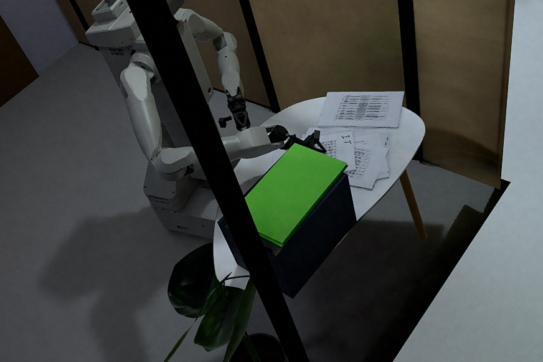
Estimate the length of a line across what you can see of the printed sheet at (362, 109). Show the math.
Physical size: about 32.7 cm
Edges: (322, 109), (400, 109)
Size in the image = 400 - 322 = 78 px
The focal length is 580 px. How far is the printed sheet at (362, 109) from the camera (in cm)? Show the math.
Depth = focal length * physical size / size in the image = 580 * 32.7 / 78 = 243.2 cm
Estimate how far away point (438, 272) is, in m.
2.68
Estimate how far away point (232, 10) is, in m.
3.34
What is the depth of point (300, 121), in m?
2.54
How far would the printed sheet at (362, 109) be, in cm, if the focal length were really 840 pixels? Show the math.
Depth = focal length * physical size / size in the image = 840 * 32.7 / 78 = 352.2 cm
